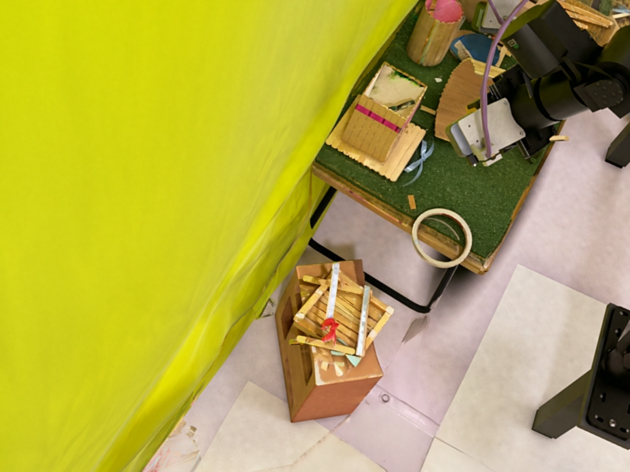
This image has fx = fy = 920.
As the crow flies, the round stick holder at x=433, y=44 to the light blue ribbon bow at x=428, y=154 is 0.2 meters.
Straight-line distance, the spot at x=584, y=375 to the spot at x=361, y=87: 0.6 meters.
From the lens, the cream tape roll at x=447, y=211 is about 1.4 meters away.
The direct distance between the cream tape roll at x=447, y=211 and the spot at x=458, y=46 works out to 0.3 meters.
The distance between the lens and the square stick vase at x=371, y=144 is 1.4 meters.
